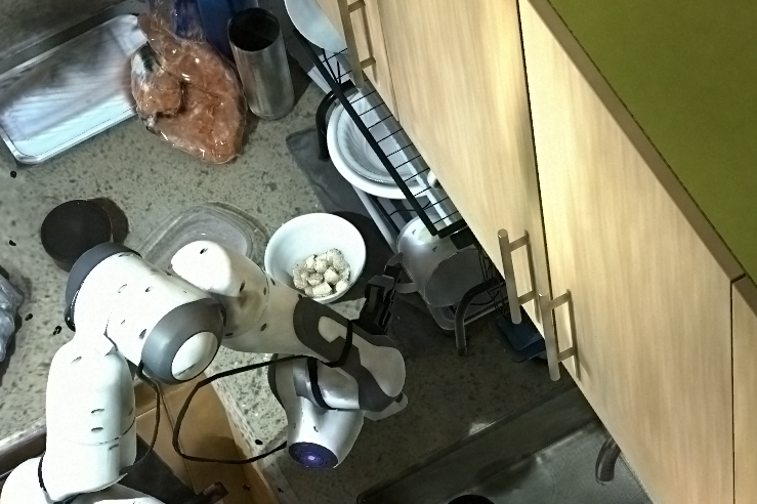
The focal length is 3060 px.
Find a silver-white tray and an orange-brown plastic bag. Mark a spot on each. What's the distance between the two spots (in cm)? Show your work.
Silver-white tray: pixel (75, 88), depth ≈ 467.3 cm
Orange-brown plastic bag: pixel (180, 115), depth ≈ 459.1 cm
Gap across the image ≈ 17.1 cm
Depth gap = 467.3 - 459.1 = 8.2 cm
Distance = √(gap across the image² + depth gap²) = √(17.1² + 8.2²) = 19.0 cm
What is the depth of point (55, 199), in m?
4.594
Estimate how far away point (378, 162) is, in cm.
447.4
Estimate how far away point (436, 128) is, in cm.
370.4
